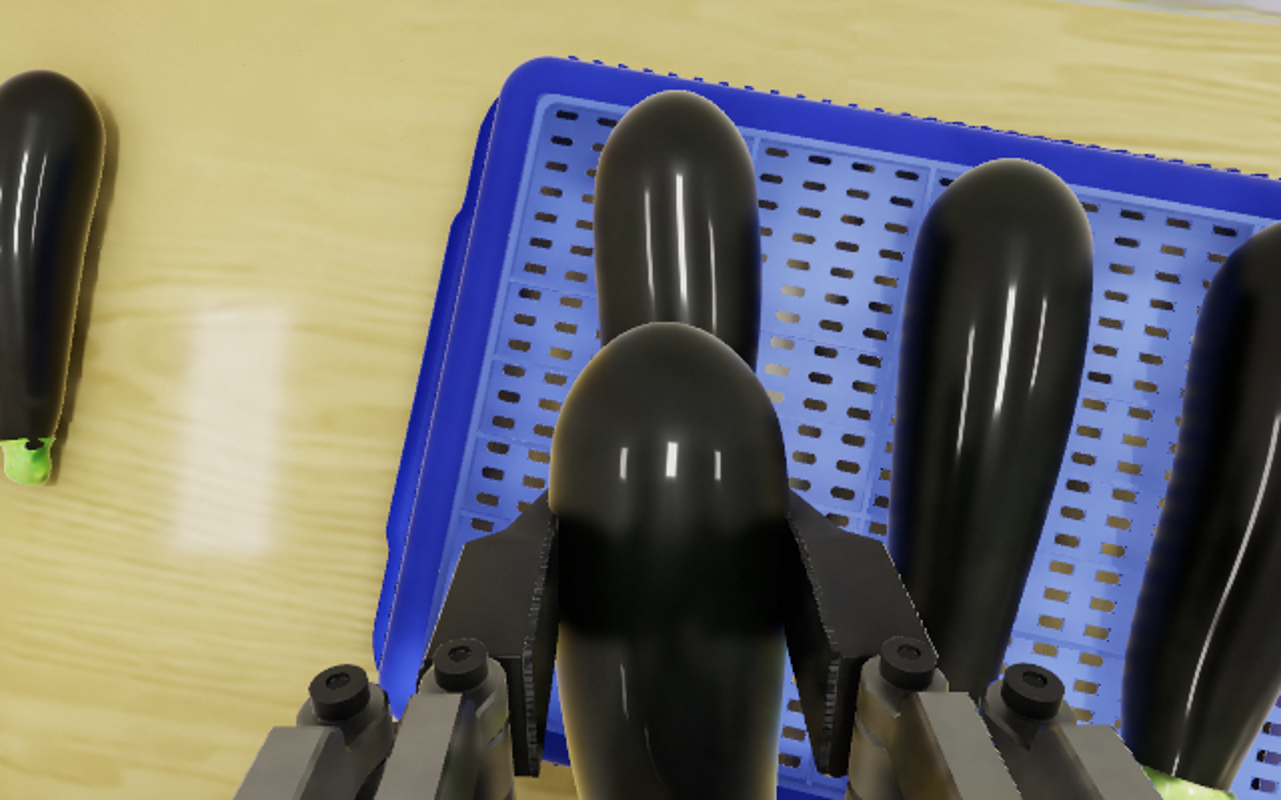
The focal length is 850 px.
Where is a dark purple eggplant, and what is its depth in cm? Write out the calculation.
Location: (679, 443)
Edges: (558, 561), (784, 561)
Size in pixels = 784 - 558 = 226 px
True size ≈ 3.6 cm
Distance = focal length · true size / size in pixels = 850 · 3.6 / 226 = 13.5 cm
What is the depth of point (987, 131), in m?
0.235
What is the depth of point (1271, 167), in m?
0.322
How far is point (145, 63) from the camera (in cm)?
36.0
